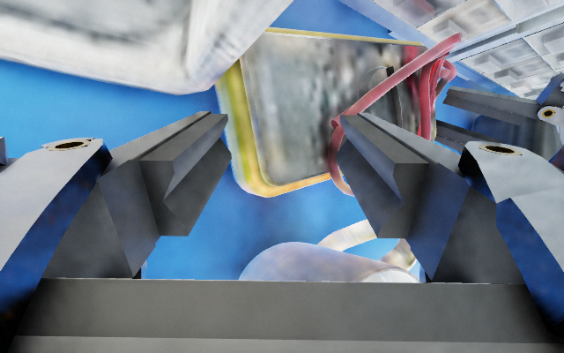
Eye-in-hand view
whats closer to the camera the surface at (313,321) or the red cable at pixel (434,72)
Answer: The surface at (313,321).
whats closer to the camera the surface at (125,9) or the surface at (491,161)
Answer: The surface at (491,161).
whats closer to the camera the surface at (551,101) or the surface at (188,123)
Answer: The surface at (188,123).
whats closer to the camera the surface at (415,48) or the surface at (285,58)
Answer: The surface at (285,58).
